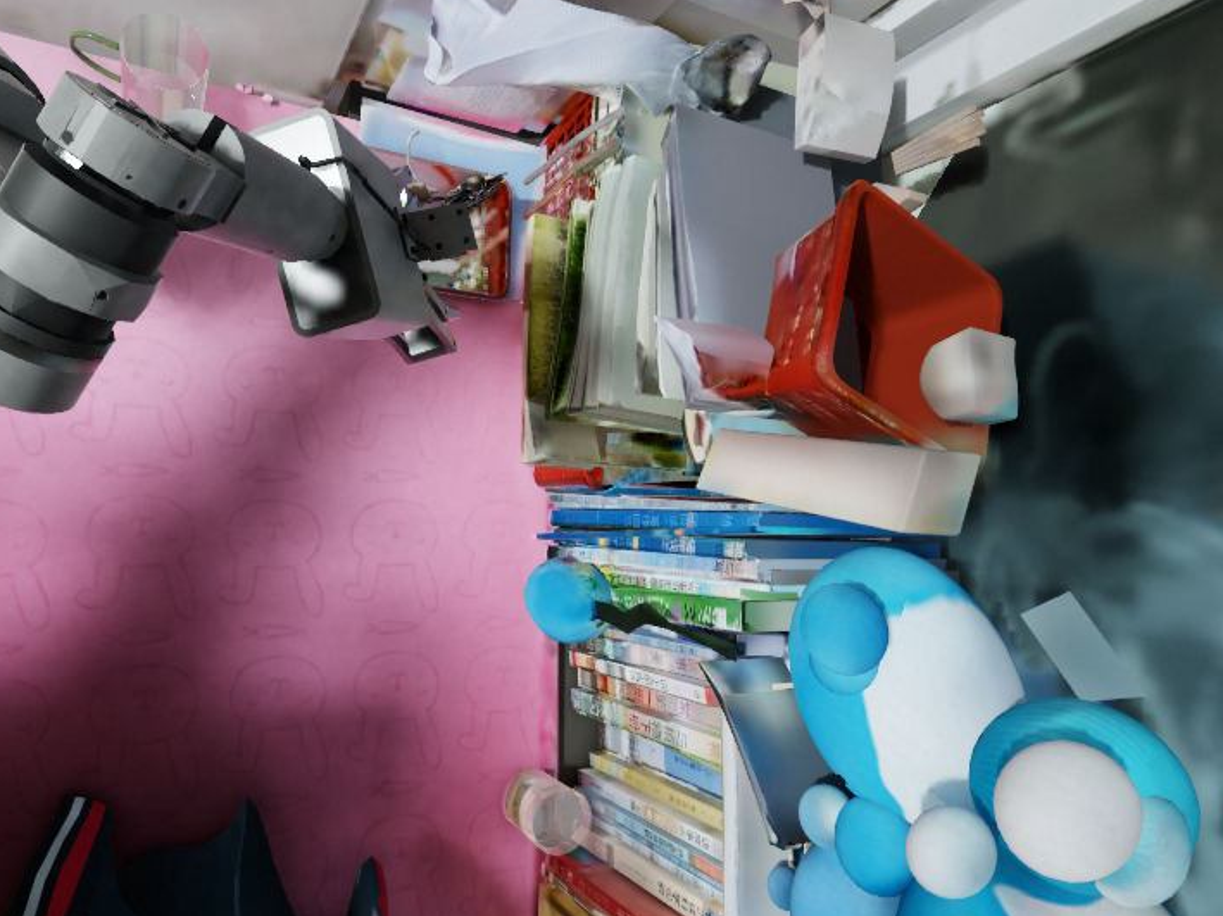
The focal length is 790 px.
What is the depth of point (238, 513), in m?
0.637
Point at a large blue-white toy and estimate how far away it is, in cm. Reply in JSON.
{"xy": [935, 671], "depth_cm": 42.0}
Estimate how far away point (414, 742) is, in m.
0.676
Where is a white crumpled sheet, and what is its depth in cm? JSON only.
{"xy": [533, 38], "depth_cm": 59.1}
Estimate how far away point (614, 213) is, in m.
0.590
